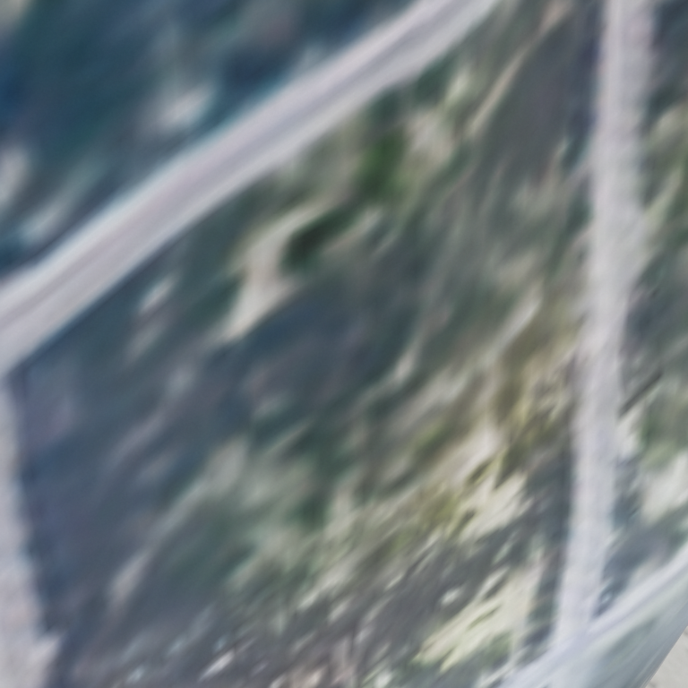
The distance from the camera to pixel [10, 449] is 300 mm.
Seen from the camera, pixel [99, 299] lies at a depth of 298 mm.
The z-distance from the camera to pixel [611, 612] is 497 mm.
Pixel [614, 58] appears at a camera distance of 376 mm.
